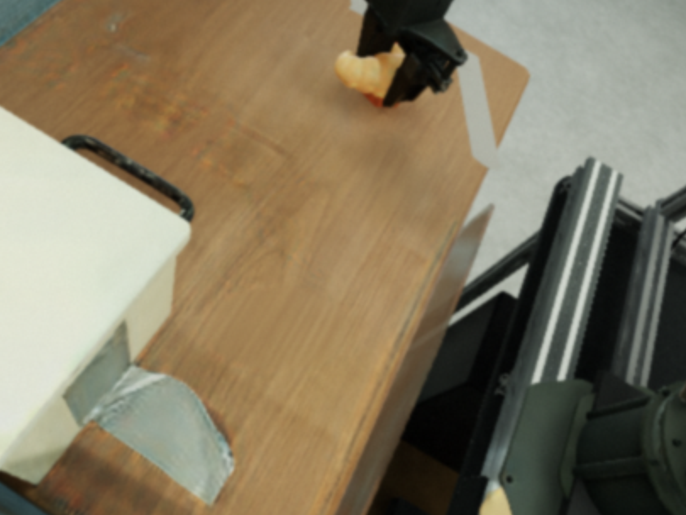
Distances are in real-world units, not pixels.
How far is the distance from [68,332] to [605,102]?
203.9cm

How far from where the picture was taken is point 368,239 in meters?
0.412

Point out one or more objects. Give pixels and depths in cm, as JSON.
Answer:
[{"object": "toy croissant", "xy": [371, 71], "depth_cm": 39.3}]

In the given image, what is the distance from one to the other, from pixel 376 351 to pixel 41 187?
246 mm

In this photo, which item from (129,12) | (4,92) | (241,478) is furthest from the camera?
(129,12)

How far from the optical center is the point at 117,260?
0.221m

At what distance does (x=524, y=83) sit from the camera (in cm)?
58.4

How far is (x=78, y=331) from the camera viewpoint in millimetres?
198

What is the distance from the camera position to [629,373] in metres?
0.436

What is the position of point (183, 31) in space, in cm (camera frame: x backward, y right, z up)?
(-45.8, -15.1, 20.0)

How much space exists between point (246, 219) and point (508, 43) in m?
1.764

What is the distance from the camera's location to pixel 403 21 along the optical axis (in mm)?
343

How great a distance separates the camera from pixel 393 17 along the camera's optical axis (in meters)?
0.338

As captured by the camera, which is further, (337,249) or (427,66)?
(337,249)

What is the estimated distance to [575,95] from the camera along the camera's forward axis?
1868mm

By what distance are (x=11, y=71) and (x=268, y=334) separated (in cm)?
29.6

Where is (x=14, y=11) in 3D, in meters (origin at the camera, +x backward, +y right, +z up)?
(-0.390, -0.271, 0.196)

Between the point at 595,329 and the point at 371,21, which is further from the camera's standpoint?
the point at 595,329
